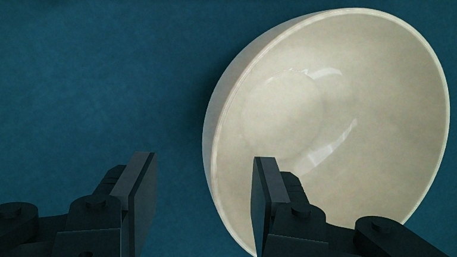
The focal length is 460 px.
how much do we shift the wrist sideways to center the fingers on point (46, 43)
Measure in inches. 2.7 to the left
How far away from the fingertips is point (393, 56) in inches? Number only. 4.7
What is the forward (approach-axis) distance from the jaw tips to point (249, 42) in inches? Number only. 3.6
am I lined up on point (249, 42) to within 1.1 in no
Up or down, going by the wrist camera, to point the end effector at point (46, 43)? up
